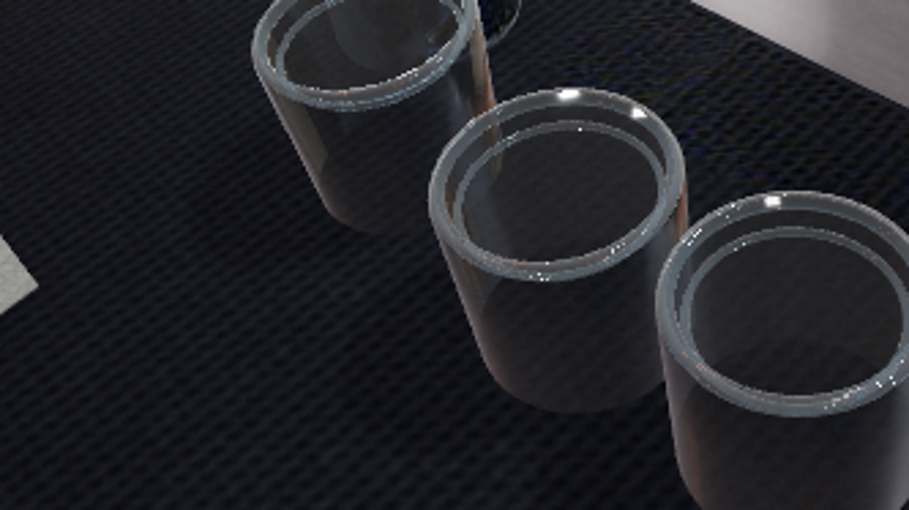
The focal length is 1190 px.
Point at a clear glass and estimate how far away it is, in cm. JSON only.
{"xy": [378, 64], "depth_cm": 43.3}
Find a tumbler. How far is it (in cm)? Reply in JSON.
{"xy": [574, 222], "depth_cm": 36.6}
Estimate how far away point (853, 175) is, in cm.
47.2
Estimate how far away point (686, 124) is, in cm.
50.5
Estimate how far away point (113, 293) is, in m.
0.477
